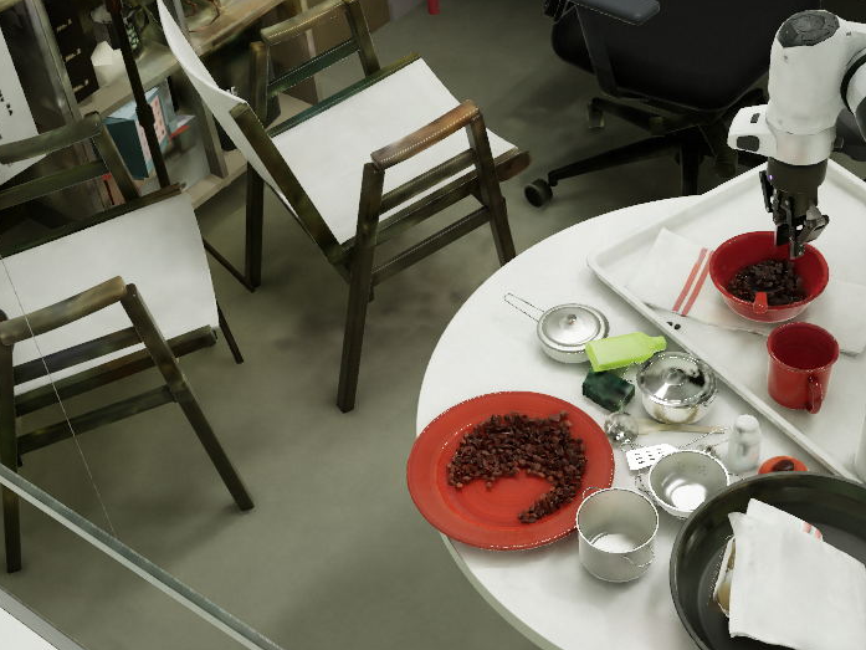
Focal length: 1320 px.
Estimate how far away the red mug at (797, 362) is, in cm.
172.5
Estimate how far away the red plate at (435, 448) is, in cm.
164.8
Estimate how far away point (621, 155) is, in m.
3.126
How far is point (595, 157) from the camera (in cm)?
314.4
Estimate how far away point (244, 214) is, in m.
3.272
